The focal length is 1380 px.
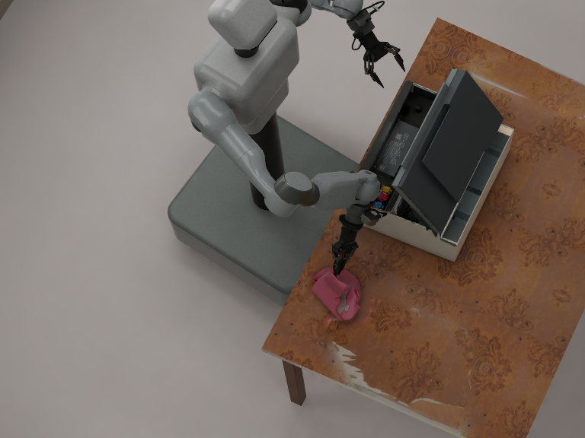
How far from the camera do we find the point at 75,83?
5.536 meters

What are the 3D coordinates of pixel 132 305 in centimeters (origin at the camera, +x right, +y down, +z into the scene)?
(-60.2, 32.4, 517.3)

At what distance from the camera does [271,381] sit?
5035mm

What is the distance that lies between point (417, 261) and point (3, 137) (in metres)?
1.933

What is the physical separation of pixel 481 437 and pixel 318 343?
57.6 centimetres

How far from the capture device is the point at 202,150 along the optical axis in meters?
5.396

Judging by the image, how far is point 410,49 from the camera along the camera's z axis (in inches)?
217.04

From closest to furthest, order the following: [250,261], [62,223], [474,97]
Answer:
[474,97] → [250,261] → [62,223]

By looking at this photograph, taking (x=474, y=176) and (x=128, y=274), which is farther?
(x=128, y=274)

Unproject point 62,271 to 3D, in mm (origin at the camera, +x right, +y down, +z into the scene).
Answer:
(-873, 198, 5238)

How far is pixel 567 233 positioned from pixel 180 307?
5.008ft

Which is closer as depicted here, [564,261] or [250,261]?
[564,261]

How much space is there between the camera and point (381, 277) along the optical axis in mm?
4380

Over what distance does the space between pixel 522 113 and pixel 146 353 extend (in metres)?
1.643

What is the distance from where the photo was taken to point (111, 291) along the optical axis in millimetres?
5197

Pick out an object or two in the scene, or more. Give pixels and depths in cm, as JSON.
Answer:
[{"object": "pink cloth", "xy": [345, 301], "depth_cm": 431.3}]

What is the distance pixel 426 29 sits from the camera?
554.3cm

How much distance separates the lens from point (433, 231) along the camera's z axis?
13.823 ft
